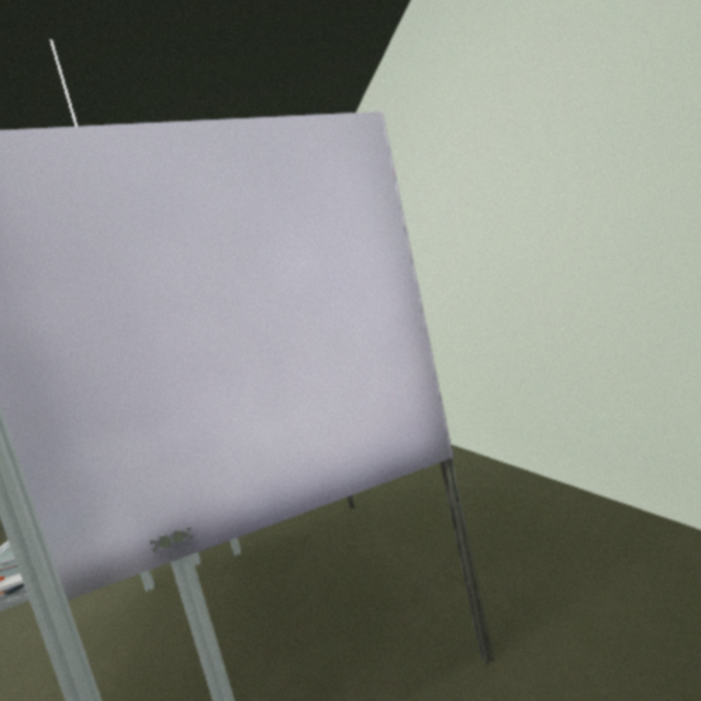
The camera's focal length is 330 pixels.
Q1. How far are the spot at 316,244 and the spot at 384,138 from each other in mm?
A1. 359 millimetres

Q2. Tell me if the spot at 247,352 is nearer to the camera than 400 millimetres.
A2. No

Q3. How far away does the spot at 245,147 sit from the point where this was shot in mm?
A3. 832 millimetres

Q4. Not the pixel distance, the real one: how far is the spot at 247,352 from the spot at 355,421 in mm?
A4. 341 millimetres

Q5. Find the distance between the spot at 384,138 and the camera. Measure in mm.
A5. 965 millimetres

